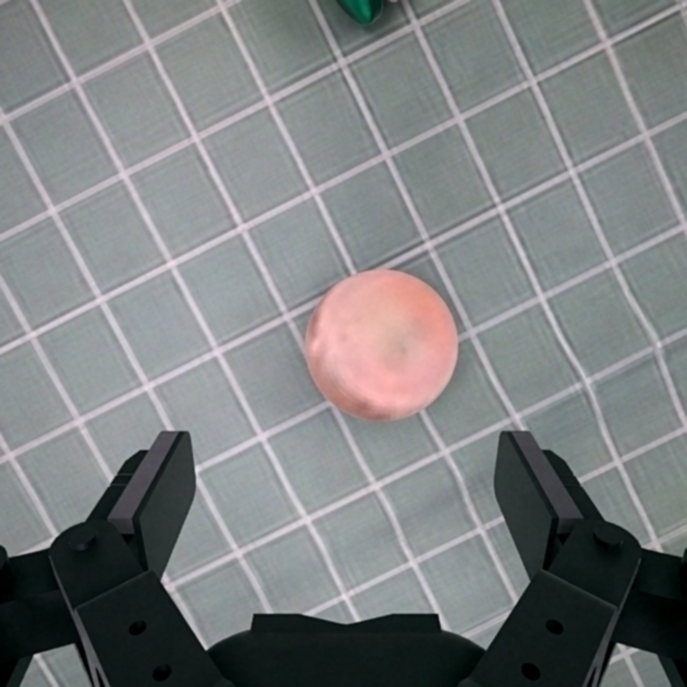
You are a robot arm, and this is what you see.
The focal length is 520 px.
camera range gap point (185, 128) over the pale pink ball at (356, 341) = 5.3 cm
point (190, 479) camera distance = 14.4 cm
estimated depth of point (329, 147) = 24.8 cm
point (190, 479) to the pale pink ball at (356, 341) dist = 7.9 cm
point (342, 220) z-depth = 25.1 cm
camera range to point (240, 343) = 25.5 cm
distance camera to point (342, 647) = 8.0 cm
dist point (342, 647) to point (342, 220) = 20.1 cm
